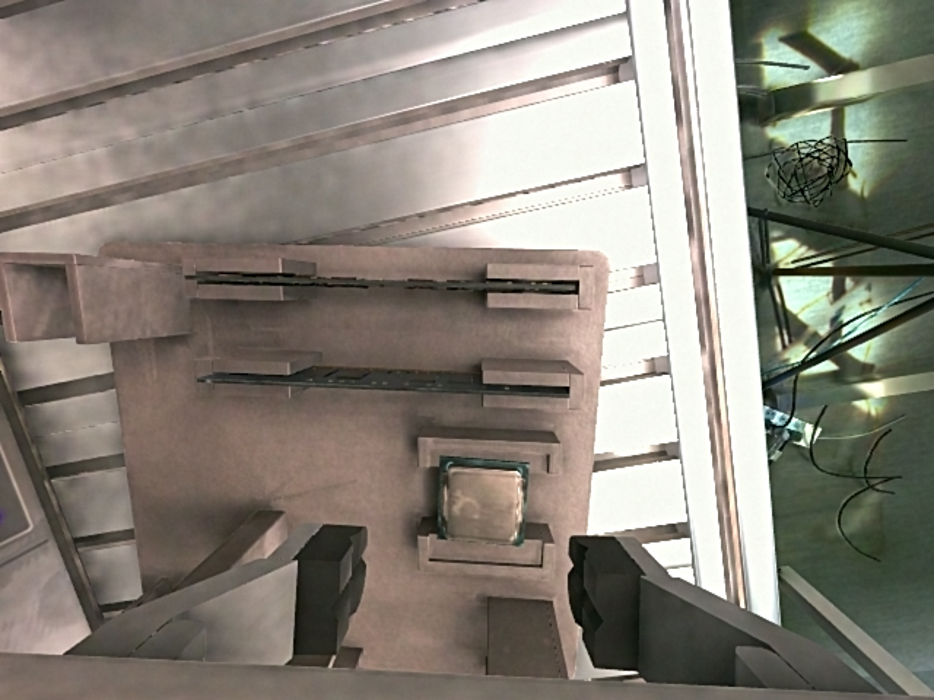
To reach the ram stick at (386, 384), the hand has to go left.
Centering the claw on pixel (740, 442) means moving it 121 millimetres right and 12 millimetres up.
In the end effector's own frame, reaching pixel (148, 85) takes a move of 144 millimetres left, 172 millimetres up and 62 millimetres forward.
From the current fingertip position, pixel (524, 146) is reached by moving 23 millimetres right, 135 millimetres up and 50 millimetres forward.
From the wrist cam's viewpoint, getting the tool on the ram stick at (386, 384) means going up.
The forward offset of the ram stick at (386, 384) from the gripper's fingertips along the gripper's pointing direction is 36 millimetres.
